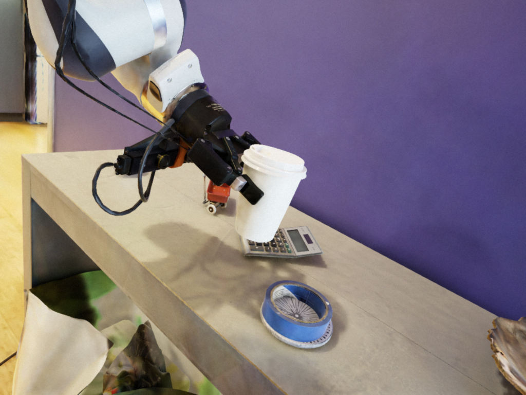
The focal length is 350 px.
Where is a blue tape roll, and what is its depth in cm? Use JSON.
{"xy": [322, 308], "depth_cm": 49.4}
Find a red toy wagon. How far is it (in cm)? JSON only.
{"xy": [219, 191], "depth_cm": 79.9}
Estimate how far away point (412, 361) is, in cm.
47.5
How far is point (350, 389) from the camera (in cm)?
40.9
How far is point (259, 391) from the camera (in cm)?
41.1
